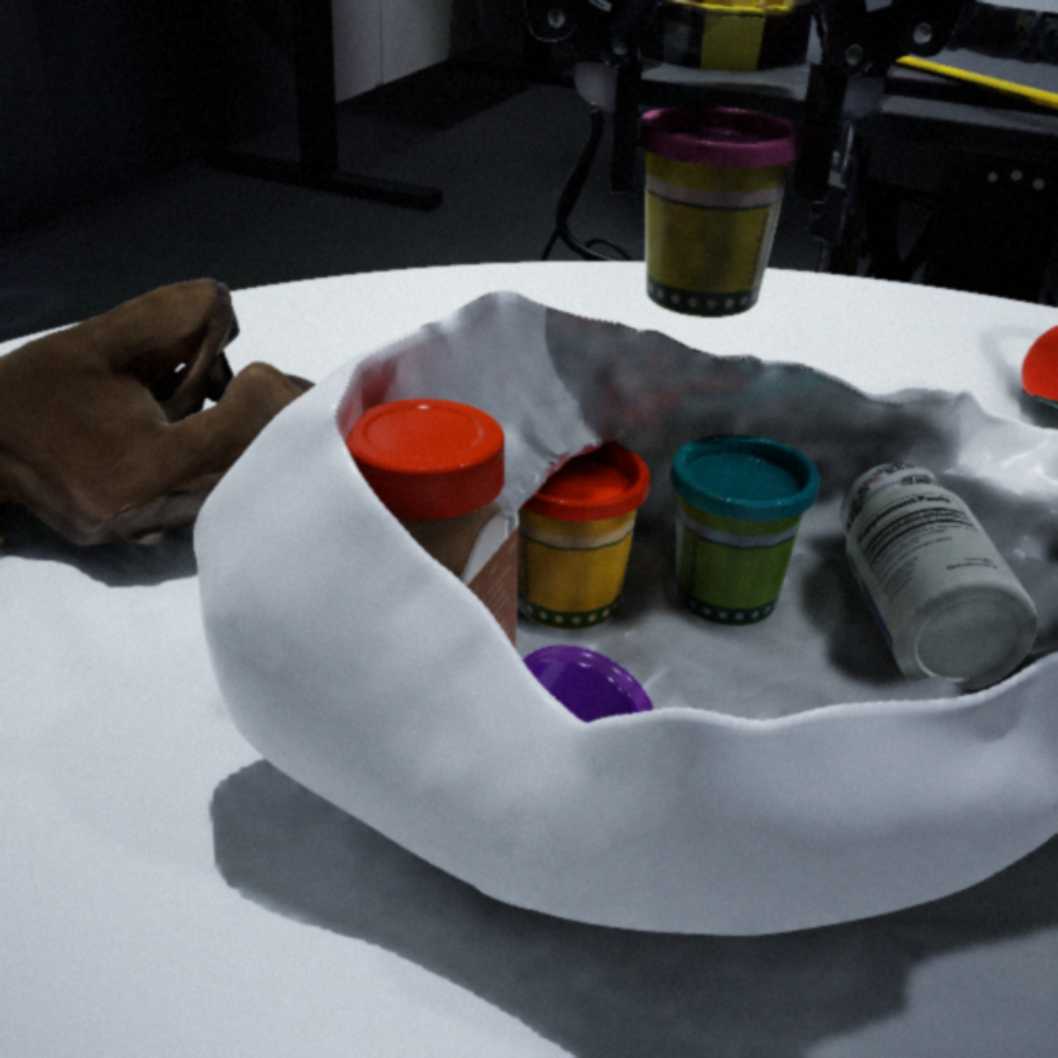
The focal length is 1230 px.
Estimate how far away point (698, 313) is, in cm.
38.9
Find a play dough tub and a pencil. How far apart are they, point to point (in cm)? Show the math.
Play dough tub: at (751, 552), depth: about 41.7 cm
Pencil: at (957, 73), depth: about 77.6 cm
Offset across the image: about 35.5 cm
Depth offset = 77.6 - 41.7 = 35.9 cm
Total distance = sqrt(offset across the image^2 + depth offset^2) = sqrt(35.5^2 + 35.9^2) = 50.5 cm
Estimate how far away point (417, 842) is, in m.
0.308
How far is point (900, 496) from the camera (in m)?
0.432
